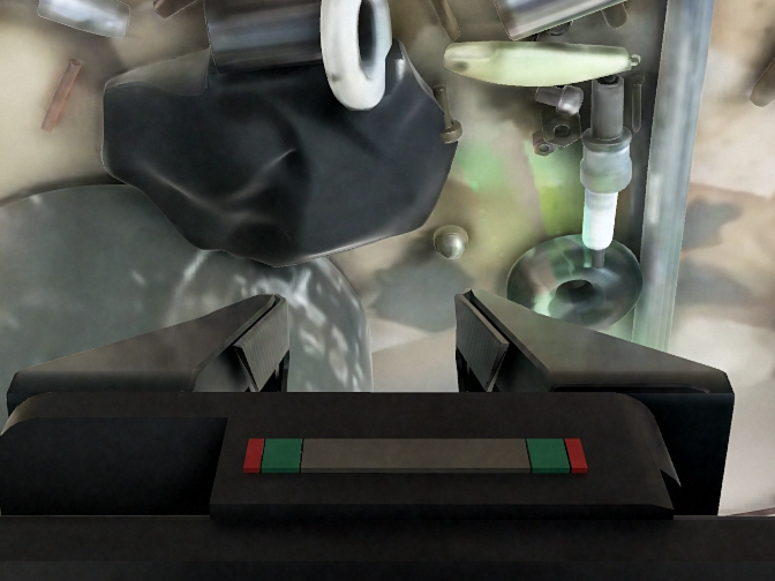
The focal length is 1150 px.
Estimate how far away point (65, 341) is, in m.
0.313
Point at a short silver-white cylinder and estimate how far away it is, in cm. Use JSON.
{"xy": [73, 14], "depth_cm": 30.6}
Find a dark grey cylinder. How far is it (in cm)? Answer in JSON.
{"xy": [287, 35], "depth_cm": 29.9}
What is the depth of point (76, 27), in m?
0.309
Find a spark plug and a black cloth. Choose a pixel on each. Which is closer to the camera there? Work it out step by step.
Spark plug: pixel (597, 226), depth ≈ 36.0 cm
Black cloth: pixel (224, 186), depth ≈ 30.7 cm
Compare the depths: 30.7 < 36.0
Answer: black cloth
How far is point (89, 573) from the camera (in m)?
0.102
